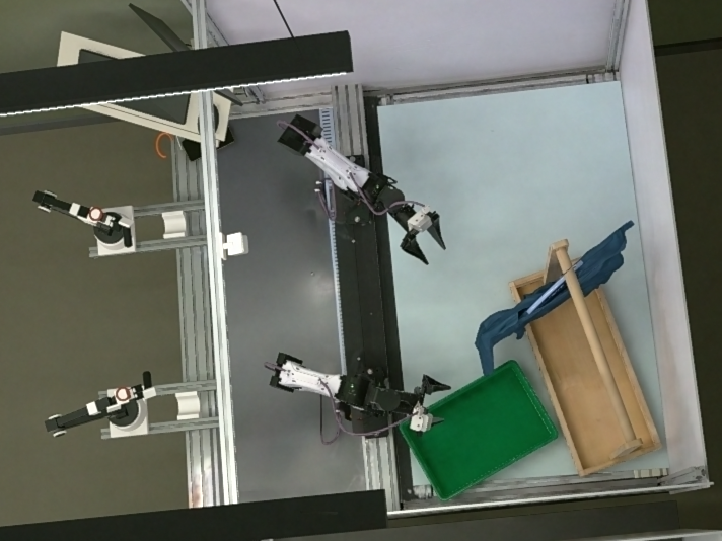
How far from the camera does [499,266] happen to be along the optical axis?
14.679 ft

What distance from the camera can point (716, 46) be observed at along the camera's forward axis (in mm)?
5240

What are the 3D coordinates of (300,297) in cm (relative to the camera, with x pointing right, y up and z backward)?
(-17.2, -7.7, -451.9)

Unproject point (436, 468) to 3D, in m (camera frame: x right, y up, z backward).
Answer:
(0.210, -0.551, -4.402)

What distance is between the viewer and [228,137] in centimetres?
460.5

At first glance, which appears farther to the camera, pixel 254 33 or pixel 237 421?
pixel 237 421

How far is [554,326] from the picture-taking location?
14.526 feet

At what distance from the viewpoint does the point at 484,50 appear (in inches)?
171.31

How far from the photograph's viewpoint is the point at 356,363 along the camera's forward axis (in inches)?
176.00

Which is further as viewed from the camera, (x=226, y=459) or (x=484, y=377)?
(x=484, y=377)

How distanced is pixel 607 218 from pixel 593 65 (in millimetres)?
463

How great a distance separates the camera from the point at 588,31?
4268 mm

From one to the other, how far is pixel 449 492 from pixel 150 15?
1.531m

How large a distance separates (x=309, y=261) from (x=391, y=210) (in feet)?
1.419

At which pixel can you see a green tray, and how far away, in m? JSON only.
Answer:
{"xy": [479, 442], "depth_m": 4.401}

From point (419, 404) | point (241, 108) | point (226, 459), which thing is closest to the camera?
point (226, 459)

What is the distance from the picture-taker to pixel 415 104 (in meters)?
4.574

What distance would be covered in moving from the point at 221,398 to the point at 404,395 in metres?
0.702

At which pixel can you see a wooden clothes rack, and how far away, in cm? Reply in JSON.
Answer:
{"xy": [590, 392], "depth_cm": 438.8}
